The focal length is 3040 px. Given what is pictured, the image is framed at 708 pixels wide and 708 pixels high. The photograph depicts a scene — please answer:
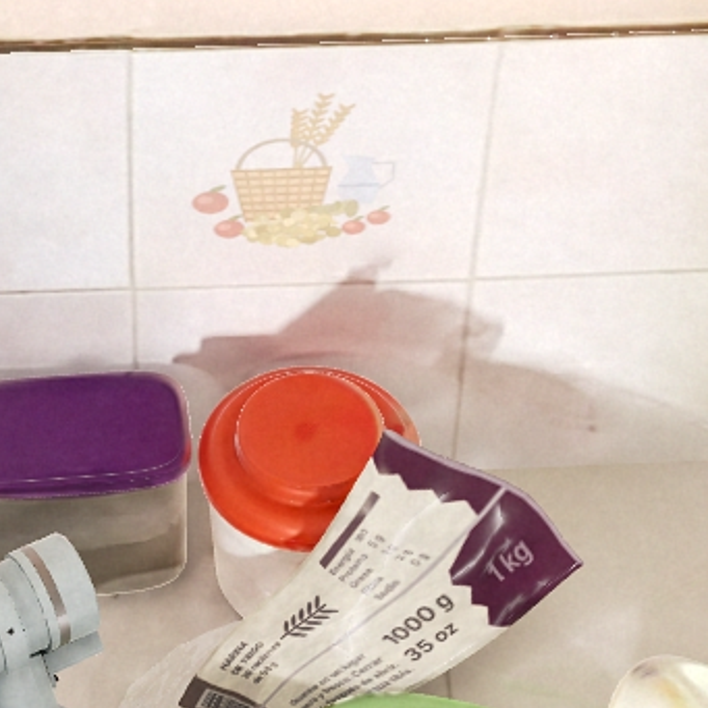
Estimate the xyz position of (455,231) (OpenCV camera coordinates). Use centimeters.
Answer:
(6.1, -7.3, 181.8)

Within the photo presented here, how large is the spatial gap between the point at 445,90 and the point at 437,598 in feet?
1.012

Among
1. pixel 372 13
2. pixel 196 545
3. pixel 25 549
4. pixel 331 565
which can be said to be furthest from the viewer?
pixel 196 545

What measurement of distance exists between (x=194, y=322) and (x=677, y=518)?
1.163 ft

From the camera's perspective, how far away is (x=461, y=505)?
1784 millimetres

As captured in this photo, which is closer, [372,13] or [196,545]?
[372,13]

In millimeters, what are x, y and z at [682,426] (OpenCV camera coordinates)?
(214, 47, 1984)

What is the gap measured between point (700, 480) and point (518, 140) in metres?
0.345

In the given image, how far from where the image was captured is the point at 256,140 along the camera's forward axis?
5.719ft

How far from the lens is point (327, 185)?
5.832 ft

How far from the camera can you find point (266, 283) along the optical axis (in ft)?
6.038

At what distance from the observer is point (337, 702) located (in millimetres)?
1806

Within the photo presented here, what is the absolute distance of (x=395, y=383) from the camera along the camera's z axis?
1.925 metres

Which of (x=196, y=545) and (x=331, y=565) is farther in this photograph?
(x=196, y=545)

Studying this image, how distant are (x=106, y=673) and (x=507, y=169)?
1.338 ft

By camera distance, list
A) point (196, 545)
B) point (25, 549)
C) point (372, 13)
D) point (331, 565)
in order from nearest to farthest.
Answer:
point (25, 549), point (372, 13), point (331, 565), point (196, 545)

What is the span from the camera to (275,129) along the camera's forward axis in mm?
1738

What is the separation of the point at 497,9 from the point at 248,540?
1.203ft

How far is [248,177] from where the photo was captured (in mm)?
1767

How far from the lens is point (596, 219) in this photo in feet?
5.968

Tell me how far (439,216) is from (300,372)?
146 mm

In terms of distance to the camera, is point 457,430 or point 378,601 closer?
point 378,601

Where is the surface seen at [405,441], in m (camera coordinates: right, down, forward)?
(0.030, 0.051, 1.769)
